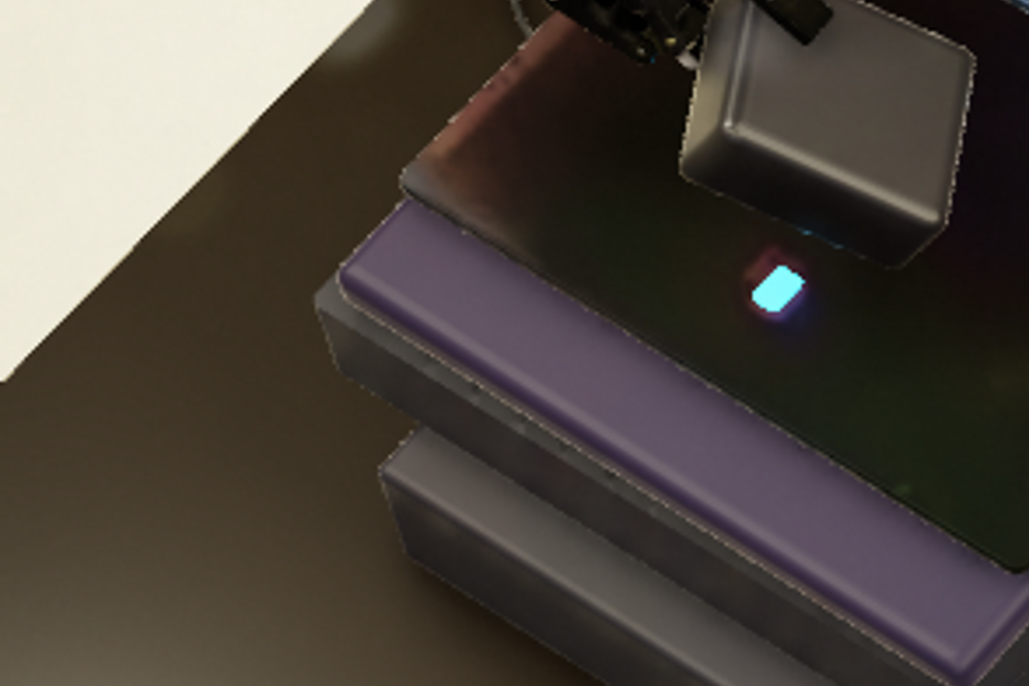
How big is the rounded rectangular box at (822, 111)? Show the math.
True size ≈ 12.3 cm
Edges: (700, 58), (955, 170)
Size in the image = √((955 − 700)² + (170 − 58)²) = 279 px
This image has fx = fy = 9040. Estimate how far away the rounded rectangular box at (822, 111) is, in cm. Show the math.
Depth = focal length × true size / size in the image = 9040 × 12.3 / 279 = 398.5 cm
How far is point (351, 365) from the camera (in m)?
4.16
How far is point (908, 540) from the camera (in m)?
3.98
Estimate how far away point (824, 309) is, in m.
4.05
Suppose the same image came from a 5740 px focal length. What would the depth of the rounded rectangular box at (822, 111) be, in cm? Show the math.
Depth = focal length × true size / size in the image = 5740 × 12.3 / 279 = 253.1 cm
